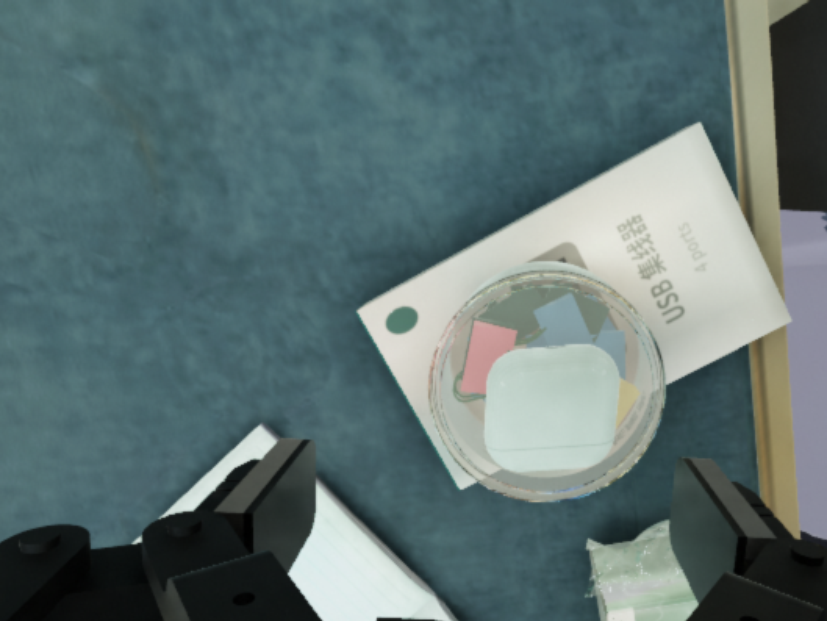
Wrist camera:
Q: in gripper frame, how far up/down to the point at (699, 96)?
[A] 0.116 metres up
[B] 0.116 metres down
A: A
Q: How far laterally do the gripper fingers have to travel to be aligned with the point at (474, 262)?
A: 0.011 metres to the left
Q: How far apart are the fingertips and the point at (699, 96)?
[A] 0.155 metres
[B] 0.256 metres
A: B
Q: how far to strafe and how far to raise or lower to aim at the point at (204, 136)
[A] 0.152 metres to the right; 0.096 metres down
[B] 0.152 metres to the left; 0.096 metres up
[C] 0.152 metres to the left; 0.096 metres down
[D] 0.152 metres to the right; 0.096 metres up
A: B
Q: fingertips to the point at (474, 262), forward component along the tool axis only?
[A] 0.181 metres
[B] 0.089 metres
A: A
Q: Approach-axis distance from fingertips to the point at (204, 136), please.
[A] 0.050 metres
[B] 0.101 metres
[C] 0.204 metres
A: C
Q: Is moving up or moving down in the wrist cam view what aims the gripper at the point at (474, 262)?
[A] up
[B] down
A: A
